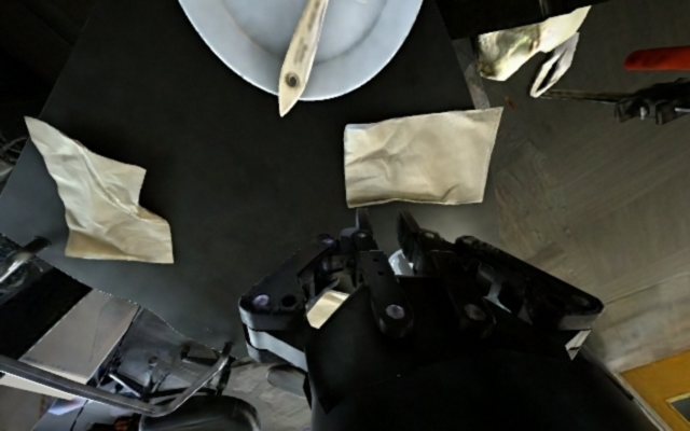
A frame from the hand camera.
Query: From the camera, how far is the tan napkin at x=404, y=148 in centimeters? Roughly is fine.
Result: Seen from the camera, the tan napkin at x=404, y=148 lies at a depth of 25 centimeters.
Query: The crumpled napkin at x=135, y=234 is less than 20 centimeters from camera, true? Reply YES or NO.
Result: NO
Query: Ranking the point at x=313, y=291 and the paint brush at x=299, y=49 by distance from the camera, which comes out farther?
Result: Of the point at x=313, y=291 and the paint brush at x=299, y=49, the one sitting further away is the paint brush at x=299, y=49.
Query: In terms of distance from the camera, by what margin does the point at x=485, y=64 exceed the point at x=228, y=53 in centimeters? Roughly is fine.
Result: The difference in camera distance, the point at x=485, y=64 minus the point at x=228, y=53, is 58 centimeters.
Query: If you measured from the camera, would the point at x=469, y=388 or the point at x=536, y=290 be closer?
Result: Out of the point at x=469, y=388 and the point at x=536, y=290, closest to the camera is the point at x=469, y=388.
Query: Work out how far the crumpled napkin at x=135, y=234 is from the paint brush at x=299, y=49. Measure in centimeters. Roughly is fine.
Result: A string stretched from the crumpled napkin at x=135, y=234 to the paint brush at x=299, y=49 would measure 28 centimeters.
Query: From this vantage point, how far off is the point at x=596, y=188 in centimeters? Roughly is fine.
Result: From the viewpoint of this photo, the point at x=596, y=188 is 115 centimeters away.
